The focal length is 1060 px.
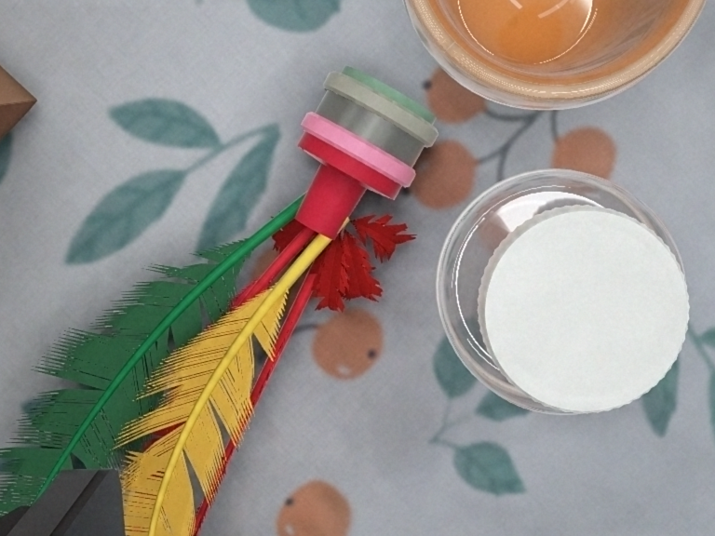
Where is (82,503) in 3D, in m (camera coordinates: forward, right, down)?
(0.132, -0.034, 0.029)

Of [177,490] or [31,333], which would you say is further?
[31,333]

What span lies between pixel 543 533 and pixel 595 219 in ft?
0.423

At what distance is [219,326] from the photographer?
1.045ft

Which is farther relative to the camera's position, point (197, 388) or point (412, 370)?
point (412, 370)

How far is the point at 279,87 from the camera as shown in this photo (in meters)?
0.343

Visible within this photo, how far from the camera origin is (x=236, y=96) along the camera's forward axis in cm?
34.4

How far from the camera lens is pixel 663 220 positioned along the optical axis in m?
0.340

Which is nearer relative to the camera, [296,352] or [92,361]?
[92,361]

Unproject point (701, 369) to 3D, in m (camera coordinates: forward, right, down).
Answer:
(0.343, 0.113, 0.033)

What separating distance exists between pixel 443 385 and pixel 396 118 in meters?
0.094

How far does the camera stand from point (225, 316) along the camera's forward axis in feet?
1.078

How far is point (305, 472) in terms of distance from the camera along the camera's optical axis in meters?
0.353

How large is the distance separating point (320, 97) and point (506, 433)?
126 mm

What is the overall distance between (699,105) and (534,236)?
0.102m

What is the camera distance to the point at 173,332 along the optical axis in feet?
1.070

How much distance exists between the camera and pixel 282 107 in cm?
34.4
